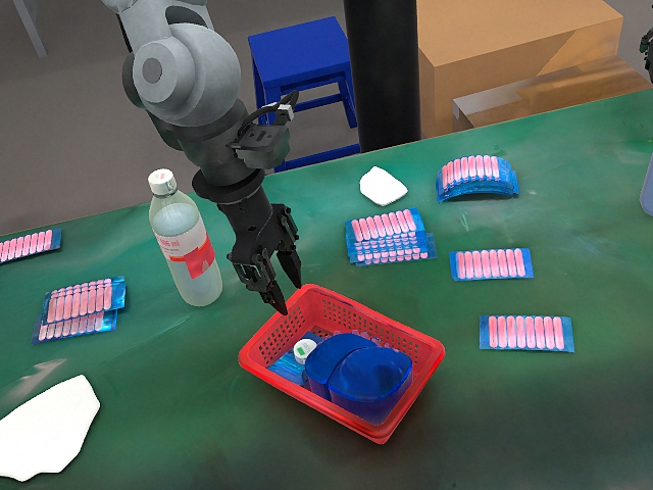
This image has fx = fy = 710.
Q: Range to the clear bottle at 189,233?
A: ~0.93 m
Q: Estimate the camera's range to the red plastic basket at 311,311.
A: ~0.98 m
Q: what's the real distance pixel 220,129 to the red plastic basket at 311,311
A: ~0.37 m
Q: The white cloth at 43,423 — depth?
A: ~0.92 m
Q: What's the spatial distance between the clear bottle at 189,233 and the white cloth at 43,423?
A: ~0.31 m
